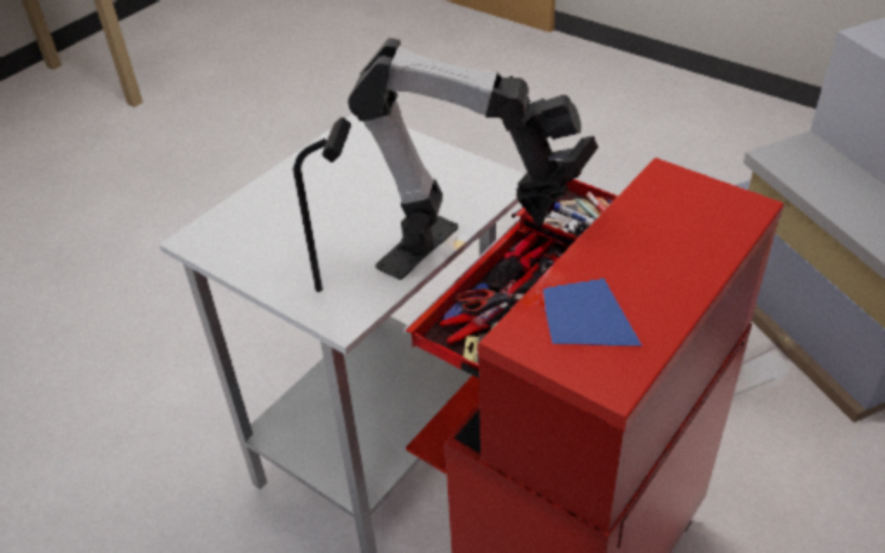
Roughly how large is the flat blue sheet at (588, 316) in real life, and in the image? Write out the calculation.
Physical size: about 12.3 cm
Opposite edges: (548, 323), (622, 311)
Size in pixels = sqrt((622 - 548)^2 + (323 - 311)^2) = 75 px
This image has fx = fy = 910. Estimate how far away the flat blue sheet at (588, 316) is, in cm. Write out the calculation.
Distance = focal length * physical size / size in pixels = 910 * 12.3 / 75 = 149.2 cm
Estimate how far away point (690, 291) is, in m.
1.51
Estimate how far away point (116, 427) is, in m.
2.70
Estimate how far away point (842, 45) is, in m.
2.54
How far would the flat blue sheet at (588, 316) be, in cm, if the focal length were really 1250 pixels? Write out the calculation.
Distance = focal length * physical size / size in pixels = 1250 * 12.3 / 75 = 205.0 cm
